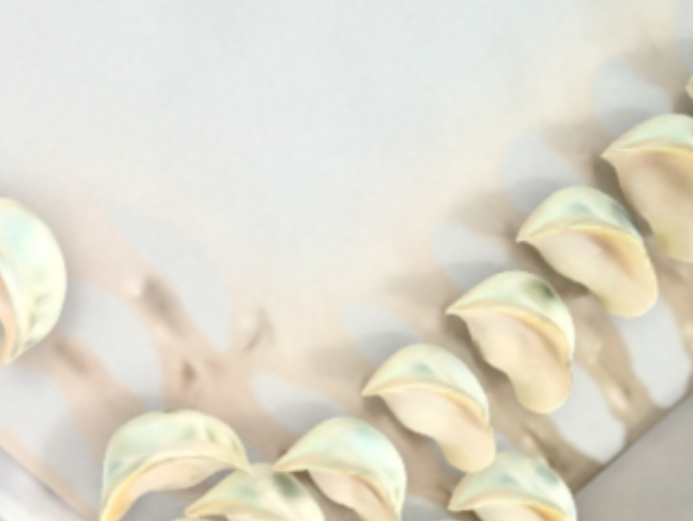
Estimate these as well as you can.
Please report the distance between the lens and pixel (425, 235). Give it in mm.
240 millimeters.
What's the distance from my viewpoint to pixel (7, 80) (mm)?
211 millimeters.
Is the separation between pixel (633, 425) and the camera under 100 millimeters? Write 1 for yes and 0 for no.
0
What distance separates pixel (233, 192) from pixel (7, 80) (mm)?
75 millimeters.
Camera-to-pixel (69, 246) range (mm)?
223 millimeters.
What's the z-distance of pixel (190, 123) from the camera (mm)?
222 millimeters.
